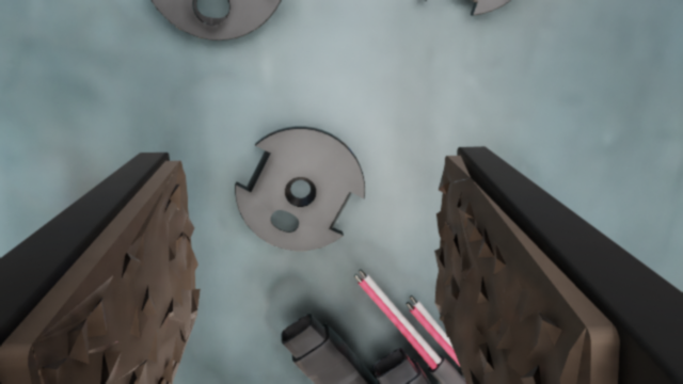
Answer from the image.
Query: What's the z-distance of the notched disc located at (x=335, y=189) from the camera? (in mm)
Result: approximately 106 mm
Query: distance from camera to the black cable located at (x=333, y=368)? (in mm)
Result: approximately 113 mm
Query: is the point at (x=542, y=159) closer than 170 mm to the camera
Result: yes
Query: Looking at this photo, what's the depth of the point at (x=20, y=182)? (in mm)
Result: approximately 106 mm
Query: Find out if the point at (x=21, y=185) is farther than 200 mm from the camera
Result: no
